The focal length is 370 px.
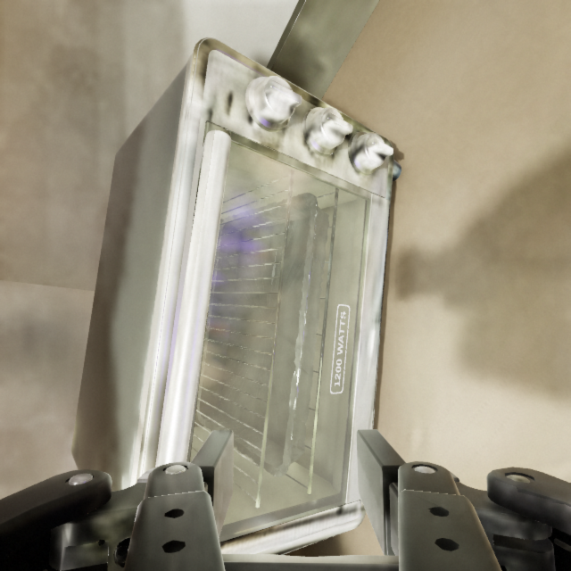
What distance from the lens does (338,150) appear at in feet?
1.280

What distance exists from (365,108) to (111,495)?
561 mm

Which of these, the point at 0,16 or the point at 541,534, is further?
the point at 0,16

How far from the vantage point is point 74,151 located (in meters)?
0.563

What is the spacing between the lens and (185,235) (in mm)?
288

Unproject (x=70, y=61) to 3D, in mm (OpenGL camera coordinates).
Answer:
(-279, 291, -483)

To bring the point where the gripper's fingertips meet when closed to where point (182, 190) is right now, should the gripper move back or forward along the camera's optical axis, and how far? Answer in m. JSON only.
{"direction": "forward", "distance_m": 0.157}

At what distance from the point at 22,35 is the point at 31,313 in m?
0.434

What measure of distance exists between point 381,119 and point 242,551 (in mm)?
516

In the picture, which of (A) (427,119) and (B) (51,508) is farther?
(A) (427,119)

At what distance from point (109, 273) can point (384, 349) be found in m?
0.346

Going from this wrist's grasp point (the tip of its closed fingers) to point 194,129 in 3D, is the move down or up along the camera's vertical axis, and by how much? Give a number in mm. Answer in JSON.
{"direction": "up", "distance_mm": 184}

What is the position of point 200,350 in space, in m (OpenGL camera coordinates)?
(-0.057, -0.043, -0.249)

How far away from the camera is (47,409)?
56.8 cm

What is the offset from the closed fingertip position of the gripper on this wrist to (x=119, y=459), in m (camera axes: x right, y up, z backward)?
(-0.146, -0.087, -0.188)

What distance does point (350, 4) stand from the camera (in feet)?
1.730

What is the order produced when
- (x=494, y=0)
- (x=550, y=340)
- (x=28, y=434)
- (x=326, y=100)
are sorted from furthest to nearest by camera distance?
(x=326, y=100) → (x=28, y=434) → (x=494, y=0) → (x=550, y=340)

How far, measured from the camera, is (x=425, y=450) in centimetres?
39.0

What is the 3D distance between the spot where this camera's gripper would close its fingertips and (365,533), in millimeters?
390

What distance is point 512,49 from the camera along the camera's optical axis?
0.375 metres

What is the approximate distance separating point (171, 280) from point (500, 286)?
29.8cm

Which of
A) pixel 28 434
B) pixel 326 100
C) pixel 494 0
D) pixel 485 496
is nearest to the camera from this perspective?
pixel 485 496

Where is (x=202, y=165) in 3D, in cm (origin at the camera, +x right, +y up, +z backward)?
(-5.7, 8.4, -25.9)

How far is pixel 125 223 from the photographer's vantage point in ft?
1.377

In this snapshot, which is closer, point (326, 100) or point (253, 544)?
point (253, 544)

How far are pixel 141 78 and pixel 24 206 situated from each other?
0.921 ft

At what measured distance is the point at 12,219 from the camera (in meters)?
0.606
